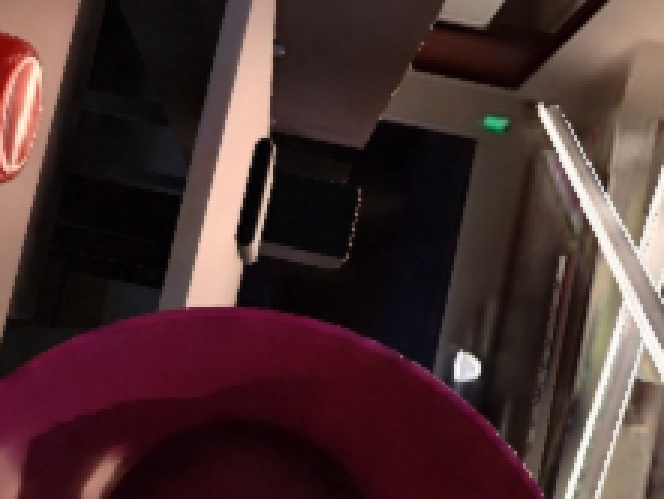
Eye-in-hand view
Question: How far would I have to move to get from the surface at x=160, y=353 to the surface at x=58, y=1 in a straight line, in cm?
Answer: 57.1 centimeters

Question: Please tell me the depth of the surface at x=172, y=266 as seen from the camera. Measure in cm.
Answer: 96.7 centimeters

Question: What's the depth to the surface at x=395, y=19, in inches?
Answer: 63.6 inches

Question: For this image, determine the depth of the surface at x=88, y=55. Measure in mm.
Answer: 1279 millimeters

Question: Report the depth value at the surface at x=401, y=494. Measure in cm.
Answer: 14.0 centimeters

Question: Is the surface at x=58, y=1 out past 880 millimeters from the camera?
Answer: no

